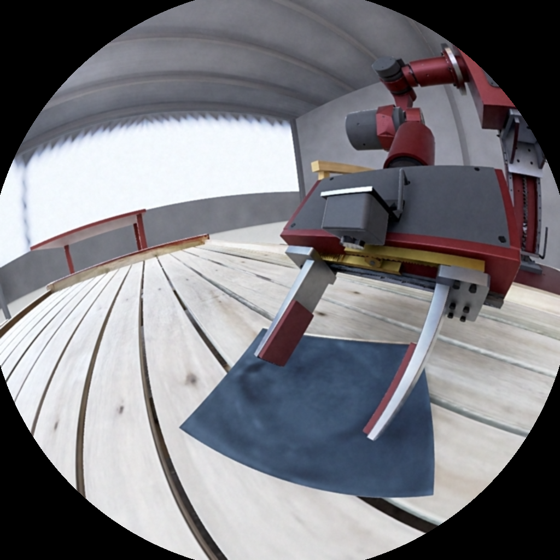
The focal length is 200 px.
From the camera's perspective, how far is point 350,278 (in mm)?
301

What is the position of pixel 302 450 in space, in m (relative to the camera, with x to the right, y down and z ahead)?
(0.011, 0.085, 0.075)

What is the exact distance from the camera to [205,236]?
1.030 metres

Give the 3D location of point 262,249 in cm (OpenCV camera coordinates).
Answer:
(-5.1, -8.9, 58.6)

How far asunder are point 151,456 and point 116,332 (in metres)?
0.205

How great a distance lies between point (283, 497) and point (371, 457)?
4.5 cm

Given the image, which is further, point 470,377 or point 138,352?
point 138,352

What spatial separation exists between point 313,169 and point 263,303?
988 mm

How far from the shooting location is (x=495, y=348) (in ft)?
0.309

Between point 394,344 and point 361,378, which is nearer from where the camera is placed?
point 361,378

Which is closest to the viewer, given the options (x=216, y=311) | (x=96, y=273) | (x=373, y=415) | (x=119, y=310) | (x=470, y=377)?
(x=373, y=415)

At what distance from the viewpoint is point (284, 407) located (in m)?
0.103

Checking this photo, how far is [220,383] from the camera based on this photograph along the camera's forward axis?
12.6 centimetres

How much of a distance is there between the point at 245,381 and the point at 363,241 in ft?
0.379

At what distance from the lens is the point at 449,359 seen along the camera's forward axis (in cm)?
10.8

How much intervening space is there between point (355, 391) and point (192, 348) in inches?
5.74

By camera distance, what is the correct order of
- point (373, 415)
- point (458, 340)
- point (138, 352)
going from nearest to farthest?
1. point (373, 415)
2. point (458, 340)
3. point (138, 352)

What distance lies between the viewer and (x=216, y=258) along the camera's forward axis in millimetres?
587

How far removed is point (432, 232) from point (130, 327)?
320mm

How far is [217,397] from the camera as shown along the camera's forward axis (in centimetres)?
11.3

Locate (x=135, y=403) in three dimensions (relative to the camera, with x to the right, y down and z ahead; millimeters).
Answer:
(-107, 92, 102)

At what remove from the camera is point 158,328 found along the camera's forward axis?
0.689 ft

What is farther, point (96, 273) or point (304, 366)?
point (96, 273)
